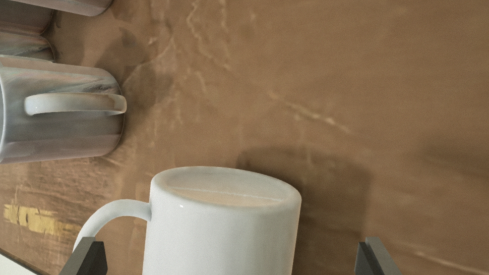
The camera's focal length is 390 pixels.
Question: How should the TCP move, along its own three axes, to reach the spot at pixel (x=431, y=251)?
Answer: Right: 0.096 m / down: 0.038 m / forward: 0.047 m

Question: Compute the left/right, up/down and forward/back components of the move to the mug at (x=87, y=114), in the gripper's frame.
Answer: Left: 0.115 m / down: 0.022 m / forward: 0.191 m

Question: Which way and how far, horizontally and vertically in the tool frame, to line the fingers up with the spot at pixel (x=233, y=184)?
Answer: Right: 0.001 m / down: 0.027 m

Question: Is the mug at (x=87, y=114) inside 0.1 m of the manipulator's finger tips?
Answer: No

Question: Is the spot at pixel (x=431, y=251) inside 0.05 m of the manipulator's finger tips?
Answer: No

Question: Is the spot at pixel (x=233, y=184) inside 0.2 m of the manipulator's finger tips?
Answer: Yes

